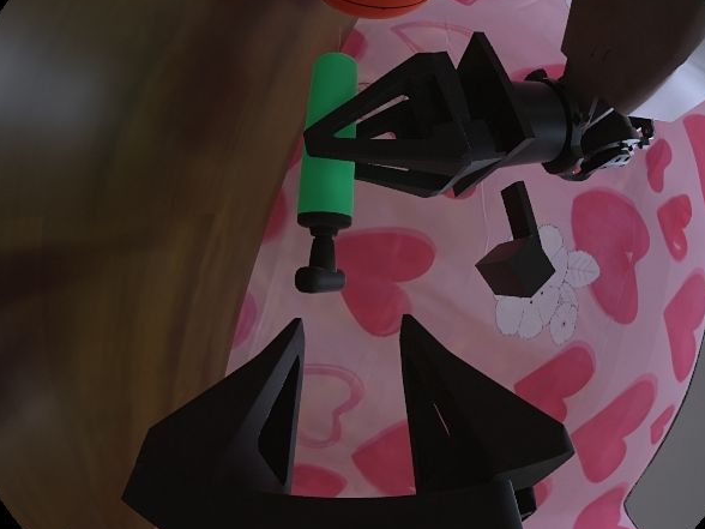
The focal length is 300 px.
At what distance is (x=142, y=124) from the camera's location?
0.124m

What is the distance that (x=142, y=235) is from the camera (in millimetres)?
160

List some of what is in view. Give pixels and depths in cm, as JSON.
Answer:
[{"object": "green hand pump", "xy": [324, 184], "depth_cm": 14.2}]

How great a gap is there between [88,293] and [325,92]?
0.176 metres

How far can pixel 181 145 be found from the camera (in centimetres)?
16.7

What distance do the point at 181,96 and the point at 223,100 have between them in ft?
0.165

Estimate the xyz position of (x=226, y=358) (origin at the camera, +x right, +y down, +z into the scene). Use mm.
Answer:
(-181, 135, 389)

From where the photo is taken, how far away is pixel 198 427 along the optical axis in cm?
4.8

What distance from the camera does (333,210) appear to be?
0.470ft

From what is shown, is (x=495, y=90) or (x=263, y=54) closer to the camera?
(x=495, y=90)

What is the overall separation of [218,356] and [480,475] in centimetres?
38.7

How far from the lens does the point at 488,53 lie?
109 mm

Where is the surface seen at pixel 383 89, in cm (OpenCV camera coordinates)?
(1.5, -8.7, 13.1)

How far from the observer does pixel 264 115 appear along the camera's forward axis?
0.266 metres

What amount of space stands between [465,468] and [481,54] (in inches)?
6.51

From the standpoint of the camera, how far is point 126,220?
14.1 cm

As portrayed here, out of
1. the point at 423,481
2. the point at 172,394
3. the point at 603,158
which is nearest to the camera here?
the point at 423,481

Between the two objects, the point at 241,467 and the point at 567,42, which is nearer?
the point at 241,467
